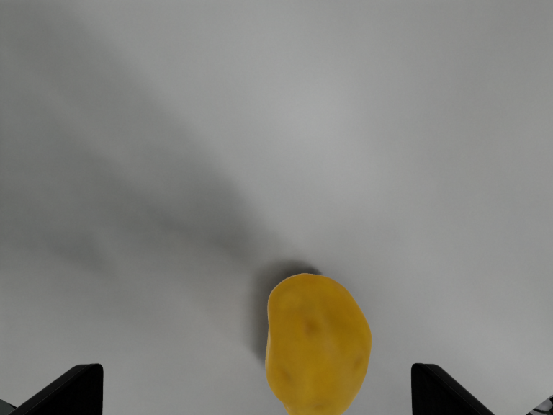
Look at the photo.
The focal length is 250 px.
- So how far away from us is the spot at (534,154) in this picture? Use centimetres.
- 17.9 centimetres
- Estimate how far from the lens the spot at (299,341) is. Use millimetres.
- 130 millimetres
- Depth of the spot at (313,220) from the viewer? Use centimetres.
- 16.7 centimetres
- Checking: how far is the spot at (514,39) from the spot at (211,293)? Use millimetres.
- 253 millimetres
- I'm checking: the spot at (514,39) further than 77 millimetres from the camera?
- yes
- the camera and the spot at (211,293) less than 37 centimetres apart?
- yes
